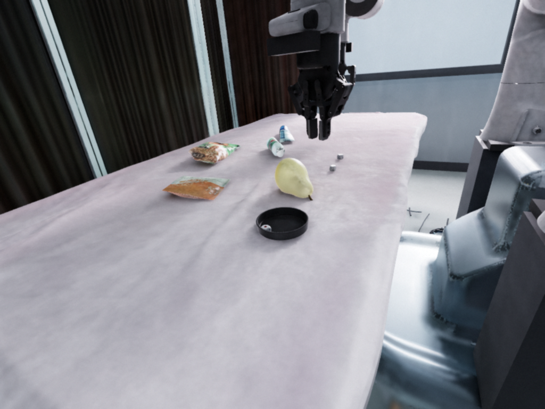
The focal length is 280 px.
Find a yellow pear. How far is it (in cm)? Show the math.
Position in the image: (294, 178)
Opposite edges: (275, 171), (310, 182)
Apparent size = √((310 - 275)² + (182 - 171)²) = 37 px
Actual size ≈ 7.4 cm
Distance from the camera = focal length · actual size / apparent size = 280 · 7.4 / 37 = 56.0 cm
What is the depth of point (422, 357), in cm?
57.8
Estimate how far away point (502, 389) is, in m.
0.421
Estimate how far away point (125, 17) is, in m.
0.793
